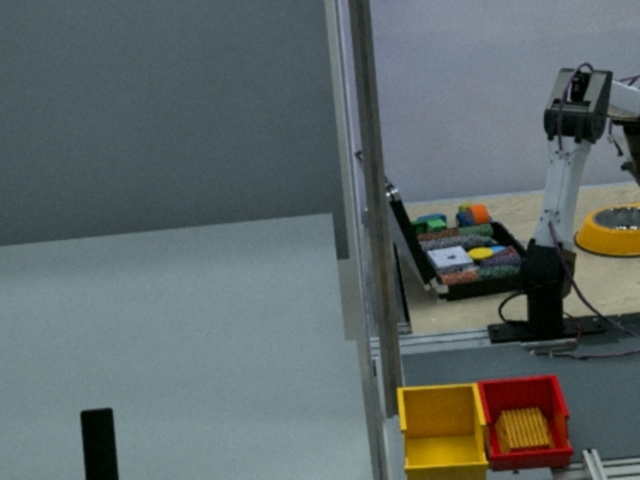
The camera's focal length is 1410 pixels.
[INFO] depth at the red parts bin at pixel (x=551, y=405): 215 centimetres.
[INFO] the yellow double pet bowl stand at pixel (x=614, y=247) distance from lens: 278 centimetres.
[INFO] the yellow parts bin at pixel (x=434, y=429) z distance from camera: 214 centimetres.
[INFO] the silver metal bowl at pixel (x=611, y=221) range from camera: 290 centimetres.
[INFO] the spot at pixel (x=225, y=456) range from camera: 217 centimetres.
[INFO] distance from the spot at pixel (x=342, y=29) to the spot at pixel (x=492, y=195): 52 centimetres.
